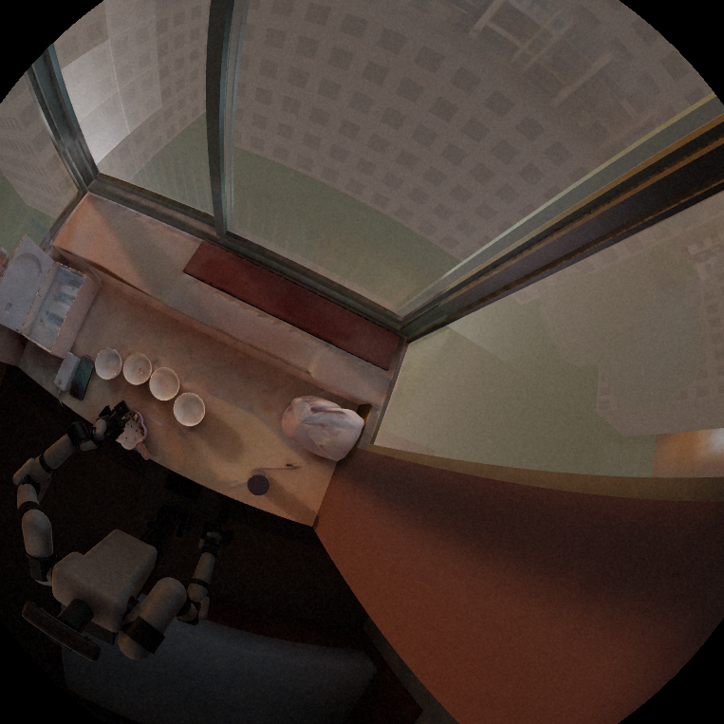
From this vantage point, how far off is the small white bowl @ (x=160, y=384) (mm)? Roughly 957 mm from the viewpoint.
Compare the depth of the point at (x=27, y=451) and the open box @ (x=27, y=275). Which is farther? The more distant is the point at (x=27, y=451).
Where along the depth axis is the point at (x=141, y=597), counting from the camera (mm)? 1016 mm.
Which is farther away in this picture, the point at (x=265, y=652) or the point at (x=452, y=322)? The point at (x=265, y=652) is farther.
